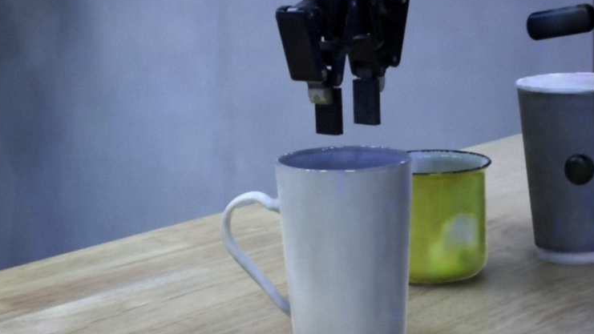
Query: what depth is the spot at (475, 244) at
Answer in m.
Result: 1.12 m
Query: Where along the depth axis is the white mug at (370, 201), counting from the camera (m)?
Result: 0.90 m
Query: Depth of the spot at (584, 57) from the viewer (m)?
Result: 3.06 m
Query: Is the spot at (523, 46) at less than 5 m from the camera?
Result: Yes
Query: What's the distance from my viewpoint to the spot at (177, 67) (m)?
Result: 2.37 m
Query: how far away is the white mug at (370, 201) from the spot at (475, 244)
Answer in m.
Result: 0.24 m
